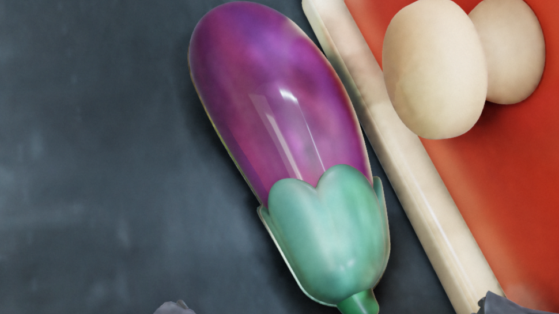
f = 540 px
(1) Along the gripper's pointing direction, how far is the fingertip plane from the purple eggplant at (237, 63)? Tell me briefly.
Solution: Roughly 5.2 cm ahead of the tips.
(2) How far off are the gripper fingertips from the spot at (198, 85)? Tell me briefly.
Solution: My estimate: 7.0 cm.
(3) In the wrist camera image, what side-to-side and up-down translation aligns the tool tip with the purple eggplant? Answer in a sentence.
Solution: Move 1.8 cm to the left and 3.0 cm up.
